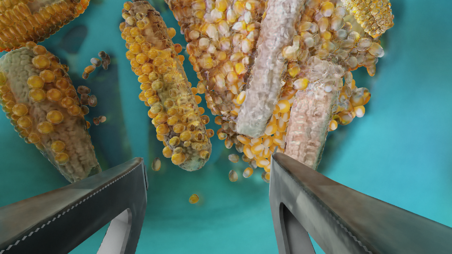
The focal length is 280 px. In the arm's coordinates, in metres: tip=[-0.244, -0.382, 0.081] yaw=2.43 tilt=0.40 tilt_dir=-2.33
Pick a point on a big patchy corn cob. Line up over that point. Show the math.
Big patchy corn cob: pixel (54, 113)
Spot straight below the gripper: (215, 132)
Gap right in the image ≈ -0.115 m
Gap up in the image ≈ 0.017 m
Image right, in the arm's axes = (cos(yaw), sin(yaw)) = (cos(2.43), sin(2.43)) = (-0.757, 0.653)
Image up, in the arm's axes = (-sin(yaw), cos(yaw)) = (-0.653, -0.757)
Move = gap right × image right + gap up × image up = -0.115 × (-0.757, 0.653) + 0.017 × (-0.653, -0.757) = (0.076, -0.088) m
New position = tip + move = (-0.244, -0.382) + (0.076, -0.088) = (-0.168, -0.470) m
Distance to move = √(0.076² + (-0.088)²) = 0.116 m
Lined up before moving (within 0.02 m)? 0.116 ≥ 0.02, so no
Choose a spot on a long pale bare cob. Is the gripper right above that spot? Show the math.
Long pale bare cob: pixel (275, 31)
Spot straight below the gripper: (215, 132)
Gap right in the image ≈ 0.044 m
Gap up in the image ≈ 0.078 m
Image right, in the arm's axes = (cos(yaw), sin(yaw)) = (cos(2.43), sin(2.43)) = (-0.757, 0.653)
Image up, in the arm's axes = (-sin(yaw), cos(yaw)) = (-0.653, -0.757)
Move = gap right × image right + gap up × image up = 0.044 × (-0.757, 0.653) + 0.078 × (-0.653, -0.757) = (-0.084, -0.030) m
New position = tip + move = (-0.244, -0.382) + (-0.084, -0.030) = (-0.328, -0.412) m
Distance to move = √((-0.084)² + (-0.030)²) = 0.089 m
Lined up (within 0.02 m)? 0.089 ≥ 0.02, so no
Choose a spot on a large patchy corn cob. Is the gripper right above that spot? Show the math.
Large patchy corn cob: pixel (167, 75)
Spot straight below the gripper: (215, 132)
Gap right in the image ≈ -0.034 m
Gap up in the image ≈ 0.045 m
Image right, in the arm's axes = (cos(yaw), sin(yaw)) = (cos(2.43), sin(2.43)) = (-0.757, 0.653)
Image up, in the arm's axes = (-sin(yaw), cos(yaw)) = (-0.653, -0.757)
Move = gap right × image right + gap up × image up = -0.034 × (-0.757, 0.653) + 0.045 × (-0.653, -0.757) = (-0.004, -0.056) m
New position = tip + move = (-0.244, -0.382) + (-0.004, -0.056) = (-0.248, -0.438) m
Distance to move = √((-0.004)² + (-0.056)²) = 0.056 m
Lined up (within 0.02 m)? 0.056 ≥ 0.02, so no
